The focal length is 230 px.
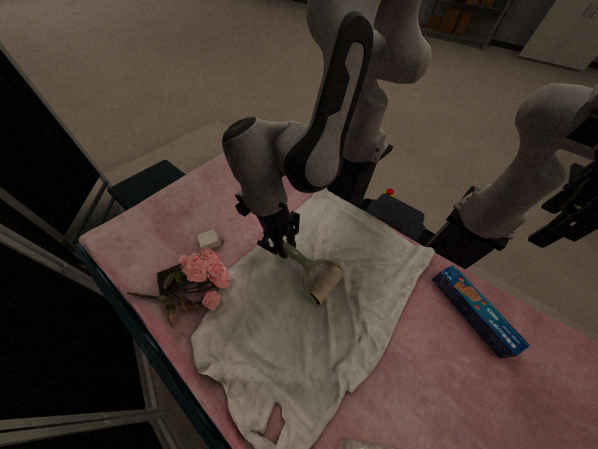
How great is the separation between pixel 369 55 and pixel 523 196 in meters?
0.56

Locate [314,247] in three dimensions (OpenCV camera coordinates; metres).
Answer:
(0.047, 0.067, 0.659)

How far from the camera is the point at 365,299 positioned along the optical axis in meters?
0.58

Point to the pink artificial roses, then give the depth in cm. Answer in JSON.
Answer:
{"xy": [213, 270], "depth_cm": 51.7}

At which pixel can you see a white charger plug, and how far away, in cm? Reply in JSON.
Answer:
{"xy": [205, 240], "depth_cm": 65.1}

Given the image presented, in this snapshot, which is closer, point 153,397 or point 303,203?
point 303,203

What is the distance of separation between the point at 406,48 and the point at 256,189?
55.0 centimetres

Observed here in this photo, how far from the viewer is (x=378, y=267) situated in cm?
63.7

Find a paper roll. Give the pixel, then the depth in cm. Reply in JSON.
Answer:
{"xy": [335, 273], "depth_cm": 57.7}

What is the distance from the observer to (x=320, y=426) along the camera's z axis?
1.431 feet

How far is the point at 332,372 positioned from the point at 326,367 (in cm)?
1.5

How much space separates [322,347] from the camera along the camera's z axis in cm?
51.7

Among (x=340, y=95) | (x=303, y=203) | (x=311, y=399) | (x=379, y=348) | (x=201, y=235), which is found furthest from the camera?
(x=303, y=203)

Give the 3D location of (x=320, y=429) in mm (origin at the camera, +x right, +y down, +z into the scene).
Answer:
(41, 393, 432)

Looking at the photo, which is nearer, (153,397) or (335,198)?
(335,198)

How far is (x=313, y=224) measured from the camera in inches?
28.50

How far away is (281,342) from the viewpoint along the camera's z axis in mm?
521

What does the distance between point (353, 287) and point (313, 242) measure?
0.558 ft

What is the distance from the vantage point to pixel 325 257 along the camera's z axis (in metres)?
0.65

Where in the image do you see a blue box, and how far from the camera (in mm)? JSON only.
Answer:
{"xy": [446, 279], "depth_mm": 582}

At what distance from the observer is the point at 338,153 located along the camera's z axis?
36.9cm
